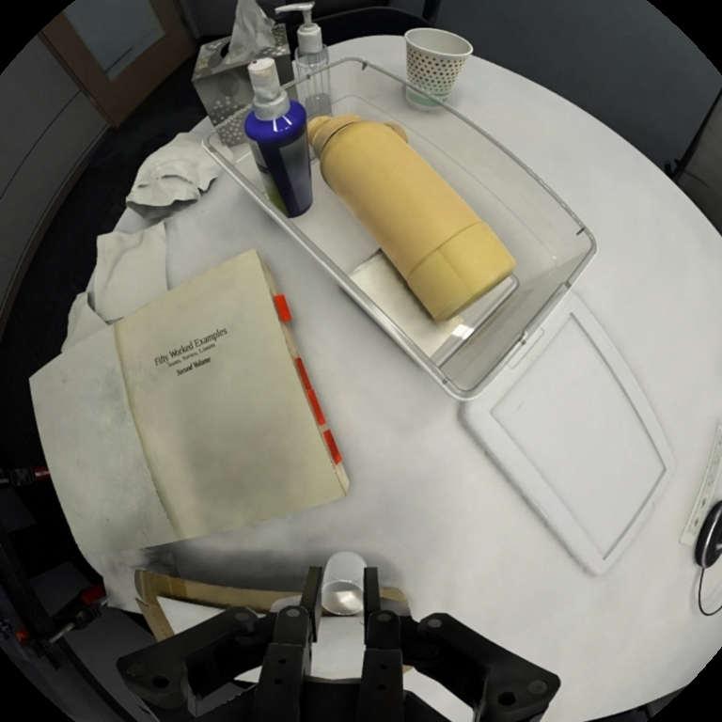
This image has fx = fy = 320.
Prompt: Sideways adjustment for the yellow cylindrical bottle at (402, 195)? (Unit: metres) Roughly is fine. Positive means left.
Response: -0.04

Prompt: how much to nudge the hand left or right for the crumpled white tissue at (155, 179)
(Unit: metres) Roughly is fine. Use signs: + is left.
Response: 0.24

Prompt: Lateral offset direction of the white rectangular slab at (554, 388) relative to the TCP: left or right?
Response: right

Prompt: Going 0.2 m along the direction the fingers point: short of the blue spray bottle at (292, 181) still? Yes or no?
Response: no

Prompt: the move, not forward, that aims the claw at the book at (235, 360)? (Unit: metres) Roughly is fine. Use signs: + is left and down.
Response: [0.10, -0.13]

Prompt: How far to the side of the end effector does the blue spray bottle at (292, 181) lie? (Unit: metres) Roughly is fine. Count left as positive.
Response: 0.05

